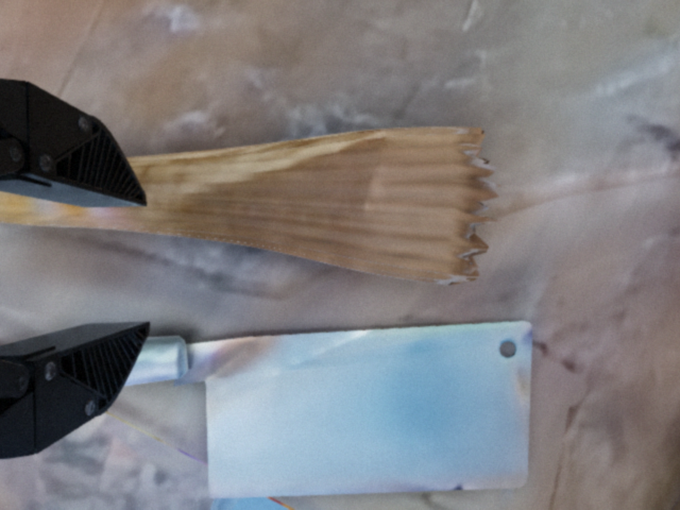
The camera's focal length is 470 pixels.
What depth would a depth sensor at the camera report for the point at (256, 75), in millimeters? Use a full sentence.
The point at (256, 75) lies at roughly 245 mm from the camera.
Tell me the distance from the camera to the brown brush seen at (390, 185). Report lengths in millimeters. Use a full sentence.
Looking through the camera, the brown brush seen at (390, 185) is about 188 mm away.
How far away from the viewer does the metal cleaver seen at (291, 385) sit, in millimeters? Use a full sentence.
The estimated depth of the metal cleaver seen at (291, 385) from the camera is 248 mm.
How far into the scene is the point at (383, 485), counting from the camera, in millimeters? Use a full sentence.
The distance from the camera to the point at (383, 485) is 254 mm.
